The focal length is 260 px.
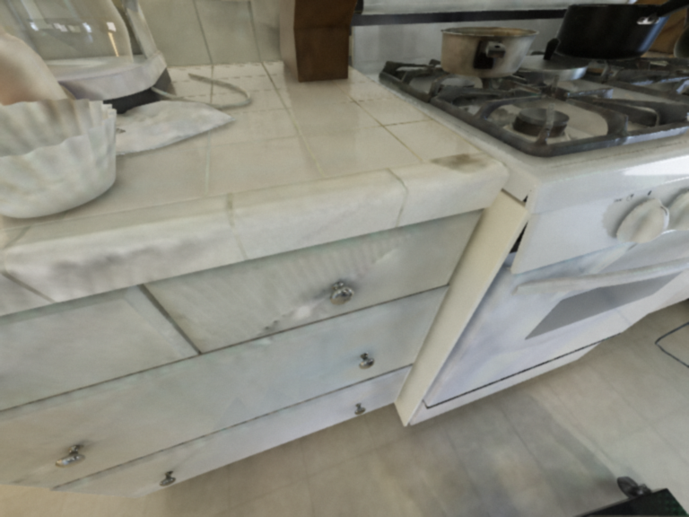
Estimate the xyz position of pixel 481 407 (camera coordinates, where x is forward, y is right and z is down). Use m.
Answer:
(0.944, 0.489, 0.534)

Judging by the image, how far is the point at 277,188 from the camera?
0.25 metres

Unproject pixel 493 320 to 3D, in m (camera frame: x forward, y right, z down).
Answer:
(0.419, 0.237, 0.099)

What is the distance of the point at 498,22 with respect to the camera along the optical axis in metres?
0.66

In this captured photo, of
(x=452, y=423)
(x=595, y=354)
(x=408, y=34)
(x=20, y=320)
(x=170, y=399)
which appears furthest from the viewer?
(x=595, y=354)

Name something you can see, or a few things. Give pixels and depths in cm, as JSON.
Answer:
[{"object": "black pot", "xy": [613, 38], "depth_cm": 53.8}, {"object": "burner grate", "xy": [654, 76], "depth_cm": 55.3}, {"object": "napkin", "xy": [152, 129], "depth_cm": 32.5}, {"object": "counter drawer", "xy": [211, 388], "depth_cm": 40.8}]

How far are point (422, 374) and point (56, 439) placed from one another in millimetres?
644

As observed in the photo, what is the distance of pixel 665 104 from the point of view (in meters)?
0.35

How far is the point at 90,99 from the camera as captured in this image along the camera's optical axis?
1.122 ft

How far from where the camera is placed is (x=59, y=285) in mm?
205

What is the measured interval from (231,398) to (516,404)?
1.00 metres

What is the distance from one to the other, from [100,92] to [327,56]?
14.28 inches

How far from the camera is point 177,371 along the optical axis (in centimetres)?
34.7

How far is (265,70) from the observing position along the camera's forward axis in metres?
0.58

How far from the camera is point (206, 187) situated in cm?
25.1

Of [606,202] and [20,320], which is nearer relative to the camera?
[20,320]

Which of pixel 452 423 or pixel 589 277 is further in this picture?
pixel 452 423

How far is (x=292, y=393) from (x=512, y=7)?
0.99 m
